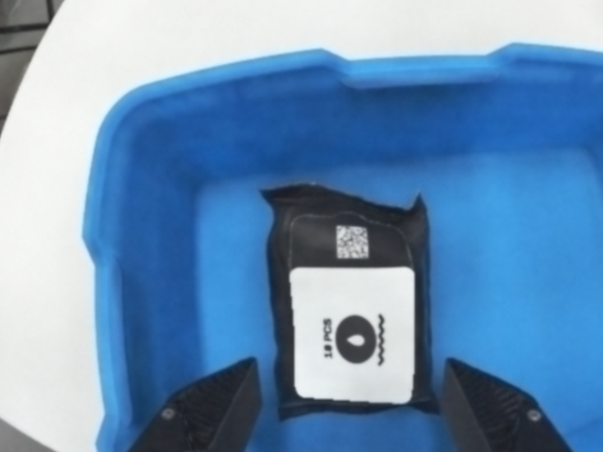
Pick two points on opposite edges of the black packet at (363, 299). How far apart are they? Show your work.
True size ~ 7.6 cm
Edge pixels: (269, 304), (430, 296)
Apparent size = sqrt((430 - 269)**2 + (304 - 296)**2) = 161 px
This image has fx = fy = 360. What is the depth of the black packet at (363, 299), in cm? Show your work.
Depth = focal length * true size / apparent size = 360 * 7.6 / 161 = 17.0 cm
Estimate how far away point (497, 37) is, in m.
0.247
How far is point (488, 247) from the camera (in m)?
0.200
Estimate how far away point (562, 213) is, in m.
0.205
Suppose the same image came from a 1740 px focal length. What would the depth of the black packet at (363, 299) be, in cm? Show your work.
Depth = focal length * true size / apparent size = 1740 * 7.6 / 161 = 82.1 cm
